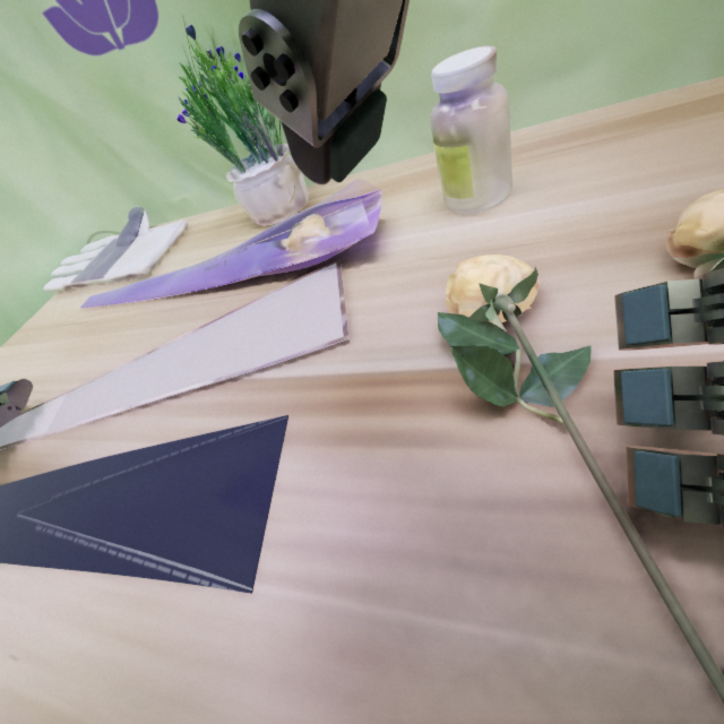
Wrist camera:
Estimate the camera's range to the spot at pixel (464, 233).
~34.4 cm
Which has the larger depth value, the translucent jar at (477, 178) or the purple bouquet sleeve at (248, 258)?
the purple bouquet sleeve
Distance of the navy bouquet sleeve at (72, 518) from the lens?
~27.4 cm
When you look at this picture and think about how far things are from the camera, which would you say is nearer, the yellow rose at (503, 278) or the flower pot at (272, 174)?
the yellow rose
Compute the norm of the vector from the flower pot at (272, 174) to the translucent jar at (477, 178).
~25.5 cm
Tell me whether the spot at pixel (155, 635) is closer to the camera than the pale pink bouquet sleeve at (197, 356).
yes
